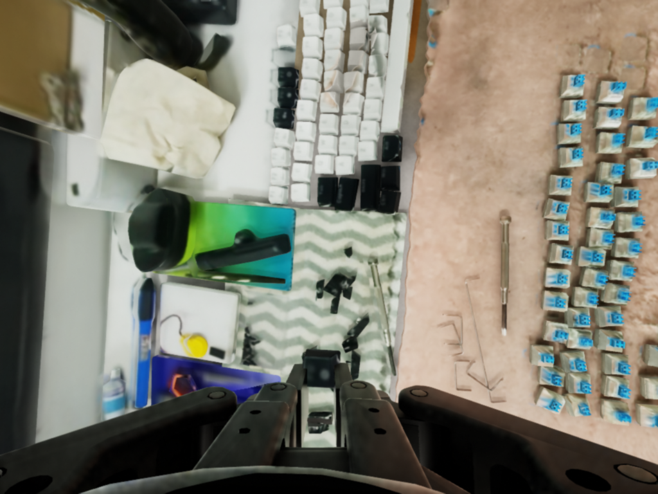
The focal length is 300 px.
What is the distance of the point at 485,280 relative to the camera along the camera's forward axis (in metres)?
0.24

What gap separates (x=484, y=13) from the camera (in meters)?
0.24

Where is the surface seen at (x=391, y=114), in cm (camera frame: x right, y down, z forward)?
(5.1, -10.8, 24.3)

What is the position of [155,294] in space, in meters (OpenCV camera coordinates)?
(-0.167, 0.046, 0.286)

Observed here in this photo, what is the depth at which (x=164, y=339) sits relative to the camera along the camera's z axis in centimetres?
28.0

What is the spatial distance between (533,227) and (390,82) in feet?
0.53

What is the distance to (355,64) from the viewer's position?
0.25 metres

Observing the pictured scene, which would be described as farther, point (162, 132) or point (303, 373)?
point (162, 132)

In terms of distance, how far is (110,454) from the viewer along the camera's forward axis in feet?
0.21

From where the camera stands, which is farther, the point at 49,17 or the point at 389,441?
the point at 49,17

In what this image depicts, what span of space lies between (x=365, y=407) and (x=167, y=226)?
22.8cm

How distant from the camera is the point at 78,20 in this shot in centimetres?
21.0

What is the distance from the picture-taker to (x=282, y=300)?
0.26 metres

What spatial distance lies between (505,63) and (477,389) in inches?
10.26

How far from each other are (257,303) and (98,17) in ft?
0.83

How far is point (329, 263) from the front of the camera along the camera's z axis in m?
0.26

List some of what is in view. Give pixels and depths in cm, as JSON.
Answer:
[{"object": "cloth bag", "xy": [166, 114], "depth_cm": 24.1}, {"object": "keyboard switch", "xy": [563, 132], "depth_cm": 21.8}, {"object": "white flat box", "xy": [214, 317], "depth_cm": 26.7}, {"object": "black keycap", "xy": [315, 362], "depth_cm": 13.2}]

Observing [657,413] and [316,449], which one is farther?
[657,413]
